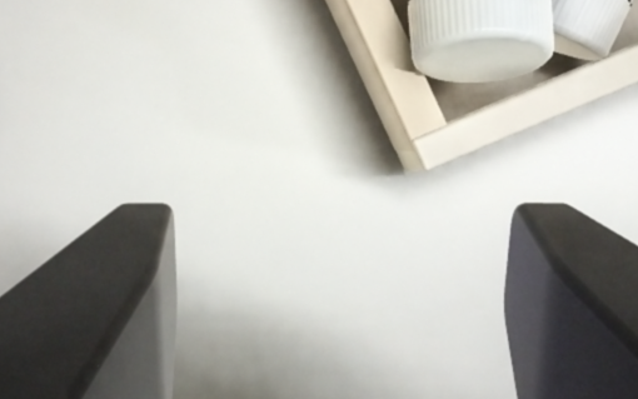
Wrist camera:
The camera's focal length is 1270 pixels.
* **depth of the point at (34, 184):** 0.23 m.
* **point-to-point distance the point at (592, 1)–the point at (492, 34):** 0.03 m.
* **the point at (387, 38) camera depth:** 0.20 m.
